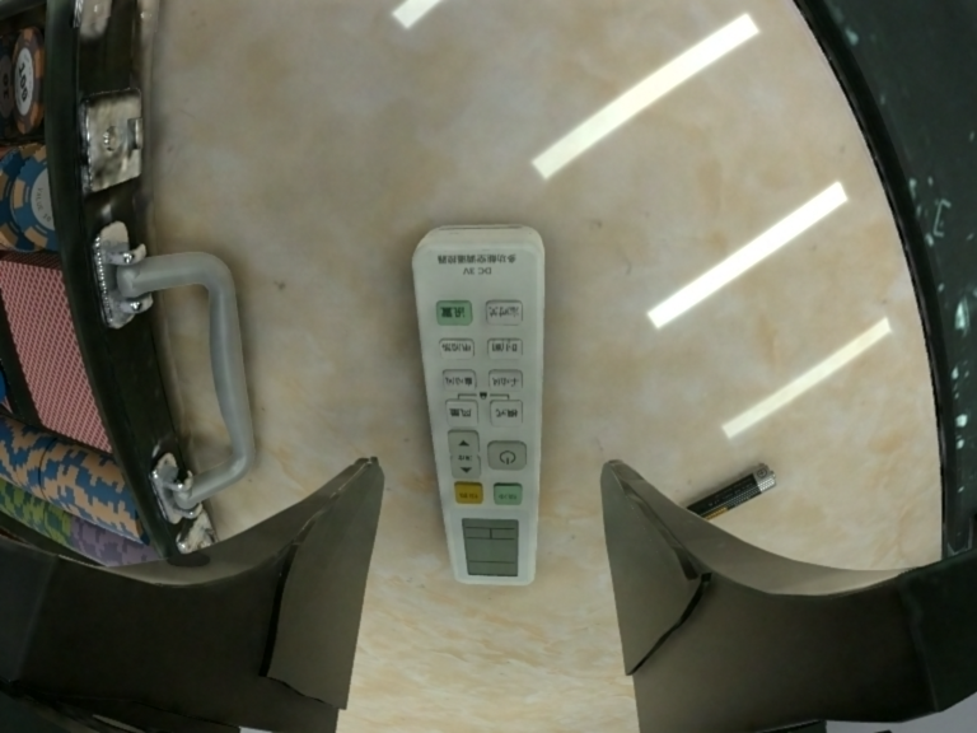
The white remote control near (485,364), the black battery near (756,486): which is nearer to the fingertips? white remote control
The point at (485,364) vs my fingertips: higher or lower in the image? higher
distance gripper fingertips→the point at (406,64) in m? 0.112
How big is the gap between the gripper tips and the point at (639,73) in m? 0.114
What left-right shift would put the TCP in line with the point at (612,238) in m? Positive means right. +0.037
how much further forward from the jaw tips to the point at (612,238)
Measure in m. 0.049
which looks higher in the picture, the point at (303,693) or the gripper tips the gripper tips
